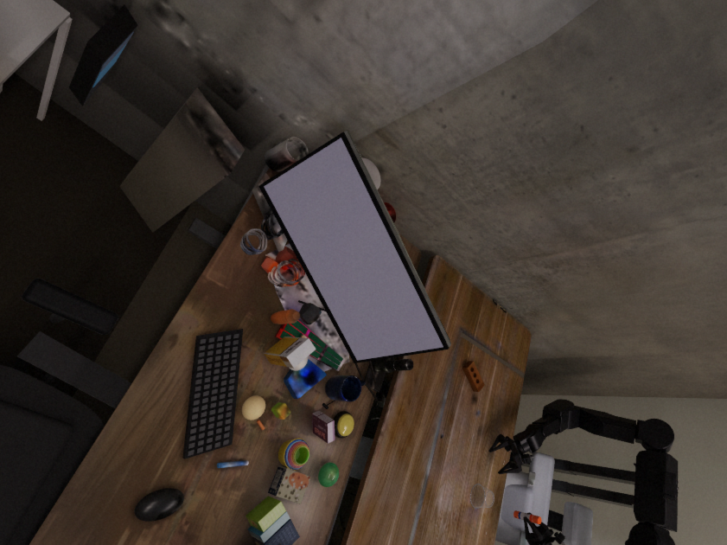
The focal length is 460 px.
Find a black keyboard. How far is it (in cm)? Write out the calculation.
Pixel: (214, 400)
Edge pixels: (207, 452), (220, 332)
Apparent span = √((220 - 207)² + (452 - 332)²) = 121 px
Actual span ≈ 31.6 cm
Distance from the camera = focal length × actual span / apparent span = 460 × 31.6 / 121 = 120.1 cm
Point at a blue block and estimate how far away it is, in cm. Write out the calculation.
Pixel: (297, 382)
Edge pixels: (287, 389), (316, 365)
Apparent span = √((316 - 287)² + (389 - 365)²) = 38 px
Actual span ≈ 11.2 cm
Distance from the camera = focal length × actual span / apparent span = 460 × 11.2 / 38 = 135.6 cm
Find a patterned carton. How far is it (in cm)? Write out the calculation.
Pixel: (297, 481)
Edge pixels: (273, 478), (305, 490)
Apparent span = √((305 - 273)² + (490 - 478)²) = 34 px
Actual span ≈ 10.2 cm
Distance from the camera = focal length × actual span / apparent span = 460 × 10.2 / 34 = 138.0 cm
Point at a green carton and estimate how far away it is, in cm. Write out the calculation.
Pixel: (271, 504)
Edge pixels: (252, 525), (279, 500)
Apparent span = √((279 - 252)² + (525 - 500)²) = 37 px
Actual span ≈ 9.6 cm
Distance from the camera = focal length × actual span / apparent span = 460 × 9.6 / 37 = 119.4 cm
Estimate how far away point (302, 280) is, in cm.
152.7
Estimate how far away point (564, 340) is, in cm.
223.5
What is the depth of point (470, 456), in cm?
183.3
